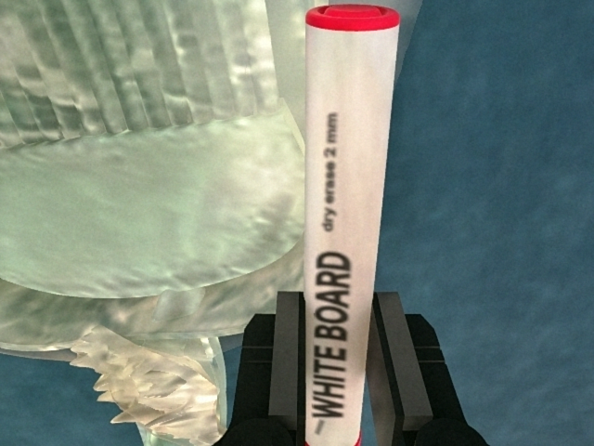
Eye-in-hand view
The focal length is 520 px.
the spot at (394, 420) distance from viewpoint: 9.2 centimetres
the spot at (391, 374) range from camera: 9.9 centimetres
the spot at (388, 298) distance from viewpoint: 11.8 centimetres
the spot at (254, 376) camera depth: 10.4 centimetres
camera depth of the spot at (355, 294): 11.0 centimetres
